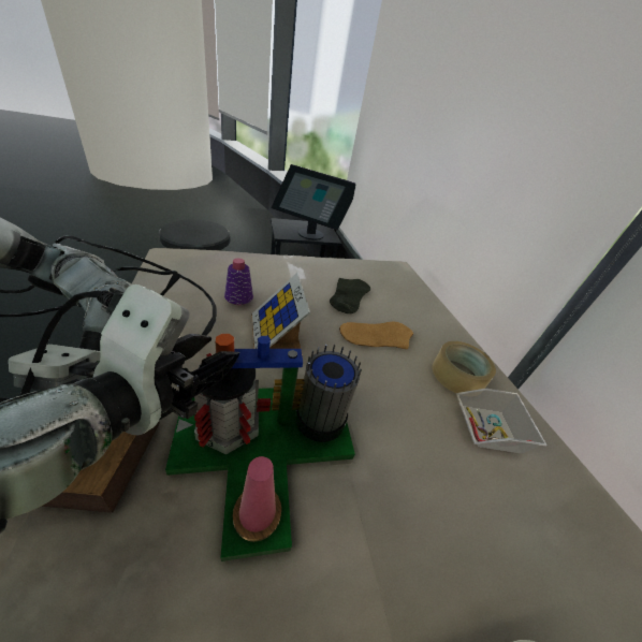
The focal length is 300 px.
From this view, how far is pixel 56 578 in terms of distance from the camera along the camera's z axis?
29.9cm

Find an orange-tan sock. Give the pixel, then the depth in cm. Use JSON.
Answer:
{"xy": [390, 332], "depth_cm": 68.9}

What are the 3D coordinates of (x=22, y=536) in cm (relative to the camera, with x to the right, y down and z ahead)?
(-31.6, 22.8, 31.9)

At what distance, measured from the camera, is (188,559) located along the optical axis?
0.325 m

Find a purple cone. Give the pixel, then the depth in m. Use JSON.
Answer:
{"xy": [239, 279], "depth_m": 0.640}

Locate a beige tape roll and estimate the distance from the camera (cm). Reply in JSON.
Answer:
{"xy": [485, 368], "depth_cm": 59.4}

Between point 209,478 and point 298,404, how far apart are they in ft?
0.486

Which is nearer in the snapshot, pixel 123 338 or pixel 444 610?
pixel 123 338

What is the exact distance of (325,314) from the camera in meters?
0.713

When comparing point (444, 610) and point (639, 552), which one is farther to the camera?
point (639, 552)

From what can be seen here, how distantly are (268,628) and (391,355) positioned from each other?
453mm

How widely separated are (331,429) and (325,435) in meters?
0.011

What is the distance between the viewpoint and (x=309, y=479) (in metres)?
0.409

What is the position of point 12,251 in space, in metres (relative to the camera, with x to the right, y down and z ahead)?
(-0.397, -0.089, 0.383)

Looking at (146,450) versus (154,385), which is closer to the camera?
(154,385)

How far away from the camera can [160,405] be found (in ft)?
0.775

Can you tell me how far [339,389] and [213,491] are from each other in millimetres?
206

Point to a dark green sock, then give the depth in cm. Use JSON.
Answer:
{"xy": [348, 292], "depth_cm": 79.6}

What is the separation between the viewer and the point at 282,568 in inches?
13.05

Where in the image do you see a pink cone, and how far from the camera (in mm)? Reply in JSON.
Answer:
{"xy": [253, 502], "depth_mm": 301}

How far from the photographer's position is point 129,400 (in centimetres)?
22.3

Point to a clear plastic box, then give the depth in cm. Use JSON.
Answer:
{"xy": [489, 403], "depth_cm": 54.6}

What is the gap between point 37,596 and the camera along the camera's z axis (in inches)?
11.34
